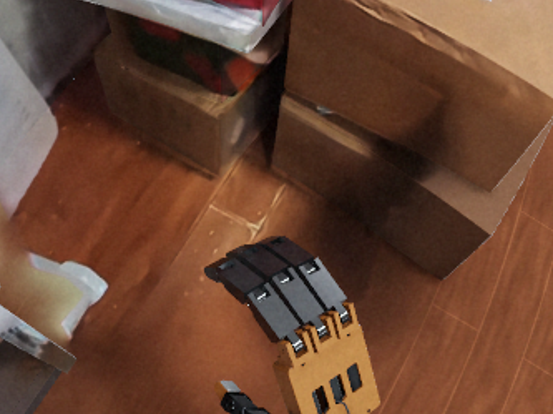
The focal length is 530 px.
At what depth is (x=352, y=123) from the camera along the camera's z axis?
45.61 inches

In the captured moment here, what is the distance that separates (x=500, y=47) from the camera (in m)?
0.853

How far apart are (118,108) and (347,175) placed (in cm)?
66.5

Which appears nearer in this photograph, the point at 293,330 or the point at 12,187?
the point at 293,330

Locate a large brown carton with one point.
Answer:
(435, 10)

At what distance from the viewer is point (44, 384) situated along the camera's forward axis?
1.041 metres

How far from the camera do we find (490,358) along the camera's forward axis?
1.257 m

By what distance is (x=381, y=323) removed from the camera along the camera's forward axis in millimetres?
1273

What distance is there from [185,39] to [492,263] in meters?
0.978

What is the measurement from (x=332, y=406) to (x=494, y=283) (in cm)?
90.1

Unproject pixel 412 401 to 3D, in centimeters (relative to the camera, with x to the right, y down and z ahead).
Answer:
(34.6, 45.5, 119.4)

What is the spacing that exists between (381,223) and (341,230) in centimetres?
11.1

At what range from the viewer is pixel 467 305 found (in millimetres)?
1315

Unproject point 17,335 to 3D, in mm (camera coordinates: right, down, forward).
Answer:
(-453, 226, 828)

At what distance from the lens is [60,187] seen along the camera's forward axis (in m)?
1.362

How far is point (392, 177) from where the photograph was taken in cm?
115.0
